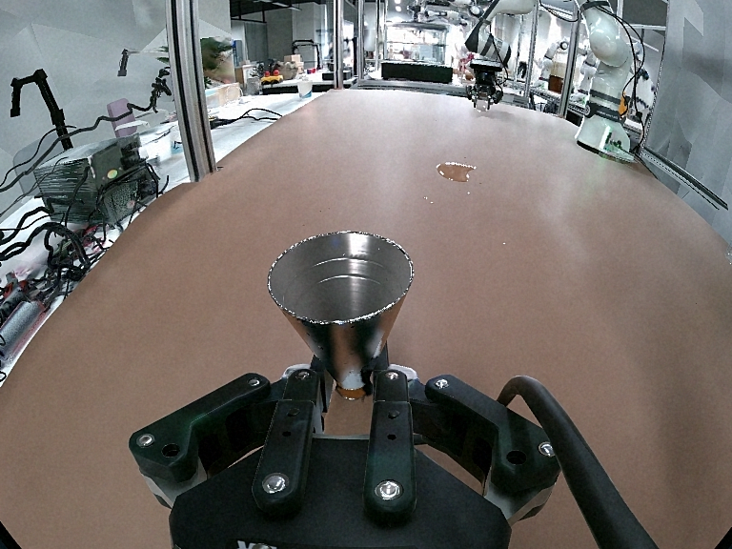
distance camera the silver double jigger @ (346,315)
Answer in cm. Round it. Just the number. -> 13
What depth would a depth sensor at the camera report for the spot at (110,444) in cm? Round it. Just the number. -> 15
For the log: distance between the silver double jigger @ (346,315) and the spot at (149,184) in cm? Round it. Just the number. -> 49
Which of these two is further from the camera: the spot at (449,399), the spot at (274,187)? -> spot at (274,187)
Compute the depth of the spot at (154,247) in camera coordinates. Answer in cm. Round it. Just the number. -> 34
